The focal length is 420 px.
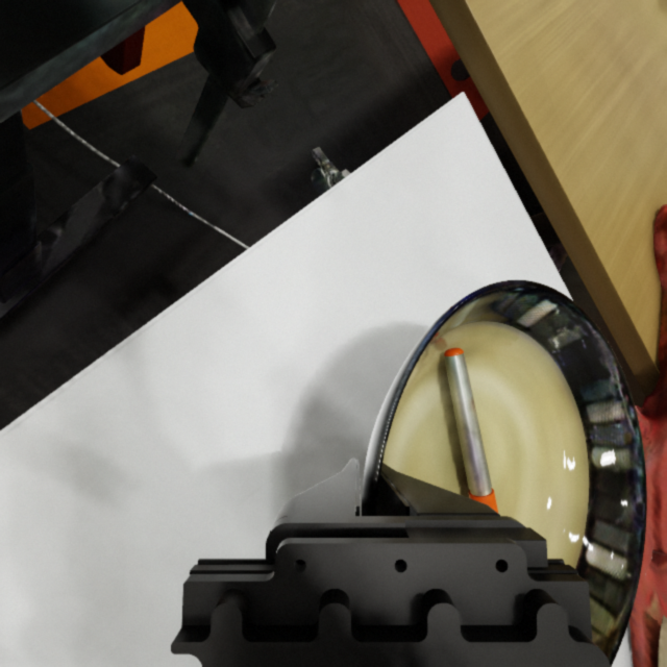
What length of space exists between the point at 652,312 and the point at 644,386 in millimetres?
97

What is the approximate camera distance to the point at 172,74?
0.971 m

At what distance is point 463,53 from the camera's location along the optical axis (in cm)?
41.5

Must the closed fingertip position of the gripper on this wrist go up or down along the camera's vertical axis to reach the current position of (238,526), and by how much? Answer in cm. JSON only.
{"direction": "down", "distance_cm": 4.3}

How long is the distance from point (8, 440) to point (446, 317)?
187 millimetres

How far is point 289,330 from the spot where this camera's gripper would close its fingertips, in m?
0.104

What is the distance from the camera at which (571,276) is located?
1.522m

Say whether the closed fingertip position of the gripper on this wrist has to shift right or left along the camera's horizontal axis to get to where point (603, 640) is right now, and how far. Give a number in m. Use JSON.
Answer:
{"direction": "right", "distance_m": 0.126}

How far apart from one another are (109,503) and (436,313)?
241 mm

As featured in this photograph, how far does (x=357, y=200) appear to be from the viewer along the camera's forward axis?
294 mm

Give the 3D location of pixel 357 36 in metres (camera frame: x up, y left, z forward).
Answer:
(0.911, -0.075, 1.302)

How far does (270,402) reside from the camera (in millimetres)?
242

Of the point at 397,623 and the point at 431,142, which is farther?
the point at 431,142

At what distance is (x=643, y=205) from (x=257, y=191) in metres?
0.802

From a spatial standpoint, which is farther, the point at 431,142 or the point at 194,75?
the point at 194,75

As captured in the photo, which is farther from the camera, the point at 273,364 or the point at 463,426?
the point at 273,364

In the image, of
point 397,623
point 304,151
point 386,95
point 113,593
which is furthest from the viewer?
point 386,95

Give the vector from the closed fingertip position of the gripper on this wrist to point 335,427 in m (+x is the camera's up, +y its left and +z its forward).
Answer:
(0.001, 0.012, 0.084)

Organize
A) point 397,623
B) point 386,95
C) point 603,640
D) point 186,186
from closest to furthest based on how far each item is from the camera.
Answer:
point 397,623
point 603,640
point 186,186
point 386,95

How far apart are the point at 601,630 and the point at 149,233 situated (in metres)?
0.943

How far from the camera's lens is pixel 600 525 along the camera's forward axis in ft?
0.811

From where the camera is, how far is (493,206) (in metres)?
0.378

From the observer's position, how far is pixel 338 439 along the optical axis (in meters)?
0.264

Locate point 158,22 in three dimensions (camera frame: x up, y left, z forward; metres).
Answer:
(0.709, 0.398, 0.967)

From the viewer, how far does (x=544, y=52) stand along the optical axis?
0.454 meters

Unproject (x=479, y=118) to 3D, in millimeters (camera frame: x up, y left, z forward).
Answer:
(812, -553, 1601)

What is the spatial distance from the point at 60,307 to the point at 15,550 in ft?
2.467
